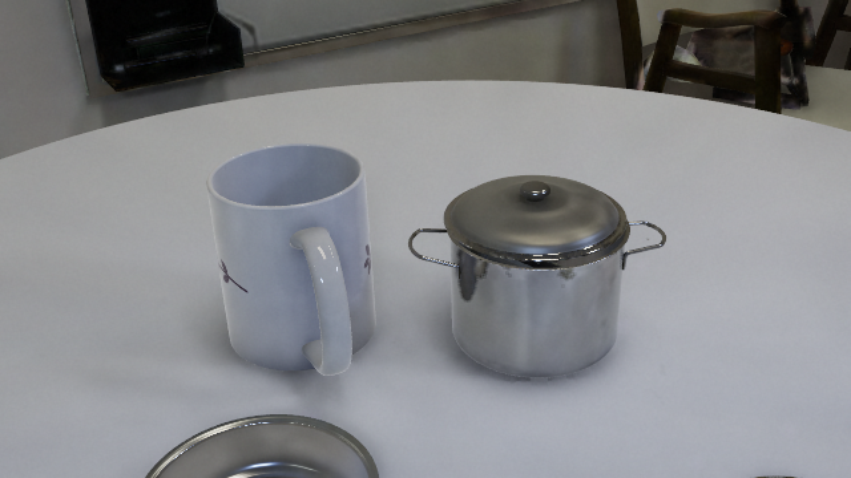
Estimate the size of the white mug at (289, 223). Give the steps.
Real size ≈ 12.5 cm
Endpoints: (283, 143), (300, 370)
Size in the image = √((300 − 283)² + (370 − 143)²) = 228 px
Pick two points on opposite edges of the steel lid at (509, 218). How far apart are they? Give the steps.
Real size ≈ 9.6 cm
Endpoints: (443, 218), (627, 218)
Size in the image = 627 − 443 = 184 px
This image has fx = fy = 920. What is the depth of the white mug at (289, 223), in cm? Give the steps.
Distance from the camera = focal length × real size ÷ size in the image = 920 × 12.5 ÷ 228 = 50.4 cm
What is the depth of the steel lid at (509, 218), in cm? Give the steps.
Distance from the camera = focal length × real size ÷ size in the image = 920 × 9.6 ÷ 184 = 48.0 cm
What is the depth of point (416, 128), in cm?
78.6
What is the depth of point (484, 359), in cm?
47.8
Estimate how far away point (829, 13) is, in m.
1.916
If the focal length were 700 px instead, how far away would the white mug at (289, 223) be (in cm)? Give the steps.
Distance from the camera = focal length × real size ÷ size in the image = 700 × 12.5 ÷ 228 = 38.4 cm
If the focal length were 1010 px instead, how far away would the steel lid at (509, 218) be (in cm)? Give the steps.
Distance from the camera = focal length × real size ÷ size in the image = 1010 × 9.6 ÷ 184 = 52.7 cm
